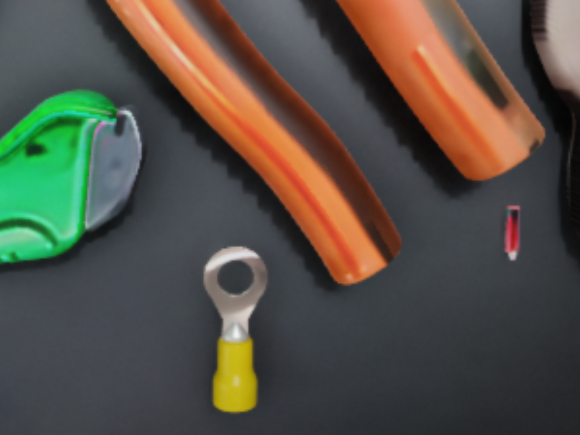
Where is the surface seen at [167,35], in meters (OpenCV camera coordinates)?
(-0.025, -0.037, 0.126)

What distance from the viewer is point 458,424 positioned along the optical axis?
183 millimetres

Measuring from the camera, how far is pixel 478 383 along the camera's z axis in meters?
0.180

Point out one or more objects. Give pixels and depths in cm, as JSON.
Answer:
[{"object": "yellow ring terminal", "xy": [237, 389], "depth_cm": 16.0}, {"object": "orange pliers", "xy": [322, 181], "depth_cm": 13.8}]

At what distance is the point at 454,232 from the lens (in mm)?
166

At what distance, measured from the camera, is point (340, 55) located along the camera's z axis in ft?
0.495

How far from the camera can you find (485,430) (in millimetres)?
184

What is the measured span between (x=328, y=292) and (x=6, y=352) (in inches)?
3.68

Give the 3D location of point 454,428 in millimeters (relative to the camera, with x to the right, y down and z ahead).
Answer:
(49, 64, 184)

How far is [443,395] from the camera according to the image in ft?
0.591

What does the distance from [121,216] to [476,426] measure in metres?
0.121

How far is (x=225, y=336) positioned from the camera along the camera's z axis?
162mm

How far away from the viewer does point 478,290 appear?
17.1cm

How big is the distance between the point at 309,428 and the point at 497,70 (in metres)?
0.111
